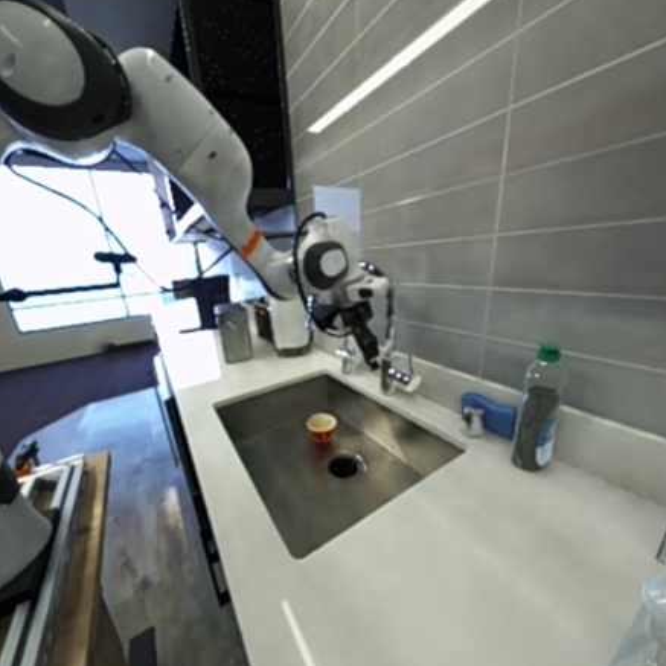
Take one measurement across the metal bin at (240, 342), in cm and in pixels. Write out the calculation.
Real size ~ 25.8 cm
Edges: (229, 303), (240, 362)
Size in pixels = sqrt((240 - 229)**2 + (362 - 303)**2) = 60 px
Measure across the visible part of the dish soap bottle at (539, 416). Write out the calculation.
Real size ~ 6.8 cm
Edges: (518, 412), (557, 420)
Size in pixels = sqrt((557 - 518)**2 + (420 - 412)**2) = 40 px
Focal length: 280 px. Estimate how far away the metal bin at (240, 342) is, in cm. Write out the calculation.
Distance = focal length * real size / size in pixels = 280 * 25.8 / 60 = 120.4 cm
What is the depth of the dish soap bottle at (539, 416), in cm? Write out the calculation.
Distance = focal length * real size / size in pixels = 280 * 6.8 / 40 = 47.6 cm
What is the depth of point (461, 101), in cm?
55.4
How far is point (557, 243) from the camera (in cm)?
47.5
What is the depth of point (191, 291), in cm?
169.7
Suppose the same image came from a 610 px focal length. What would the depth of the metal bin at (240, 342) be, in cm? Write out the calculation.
Distance = focal length * real size / size in pixels = 610 * 25.8 / 60 = 262.3 cm
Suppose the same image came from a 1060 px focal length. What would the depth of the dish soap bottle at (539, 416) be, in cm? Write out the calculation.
Distance = focal length * real size / size in pixels = 1060 * 6.8 / 40 = 180.2 cm
